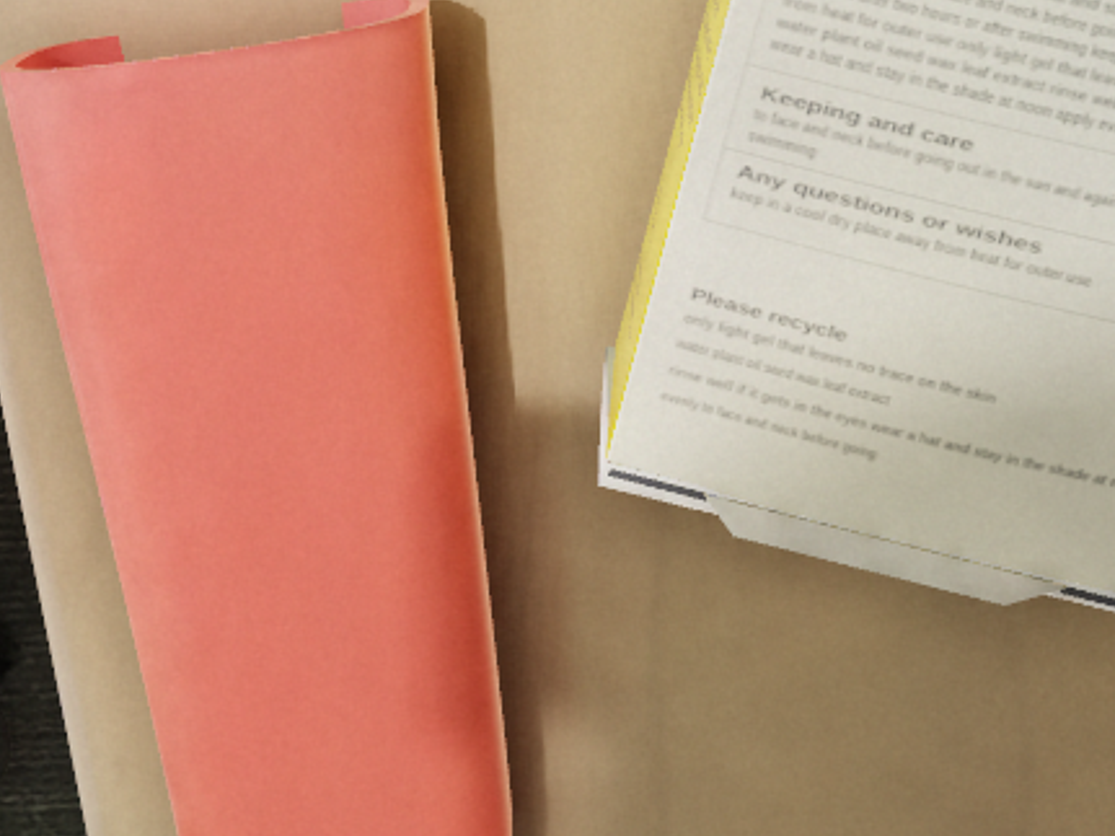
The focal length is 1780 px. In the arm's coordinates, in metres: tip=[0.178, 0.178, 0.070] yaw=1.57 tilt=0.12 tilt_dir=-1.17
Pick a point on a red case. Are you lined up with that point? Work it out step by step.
Red case: at (340, 493)
Spot straight below the gripper: (488, 278)
Error right in the image ≈ -0.013 m
Error up in the image ≈ -0.017 m
Image right, in the arm's axes = (cos(yaw), sin(yaw)) = (cos(1.57), sin(1.57)) = (0.001, 1.000)
Image up, in the arm's axes = (-sin(yaw), cos(yaw)) = (-1.000, 0.001)
Move = error right × image right + error up × image up = -0.013 × (0.001, 1.000) + (-0.017) × (-1.000, 0.001) = (0.017, -0.013) m
Target = tip + move = (0.178, 0.178) + (0.017, -0.013) = (0.195, 0.165) m
Length of the move = √(0.017² + (-0.013)²) = 0.021 m
Lined up (within 0.02 m)? 0.021 ≥ 0.02, so no
